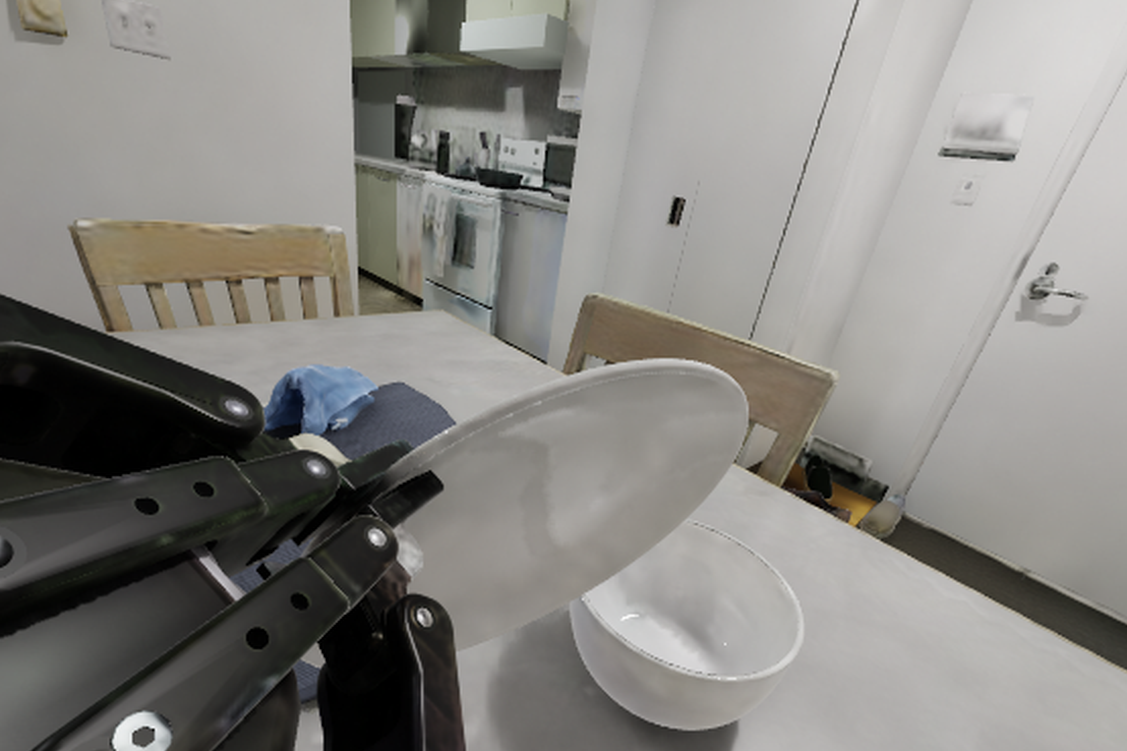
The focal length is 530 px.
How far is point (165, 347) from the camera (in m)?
0.769
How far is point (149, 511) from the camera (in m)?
0.071
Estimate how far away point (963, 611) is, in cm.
49.1
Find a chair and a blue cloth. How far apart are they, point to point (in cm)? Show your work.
Chair: pixel (133, 261), depth ~ 85.8 cm
Blue cloth: pixel (316, 406), depth ~ 58.1 cm
Offset in the image plane ~ 49.3 cm
Depth offset = 85.8 - 58.1 = 27.7 cm
Total distance = sqrt(offset in the image plane**2 + depth offset**2) = sqrt(49.3**2 + 27.7**2) = 56.5 cm
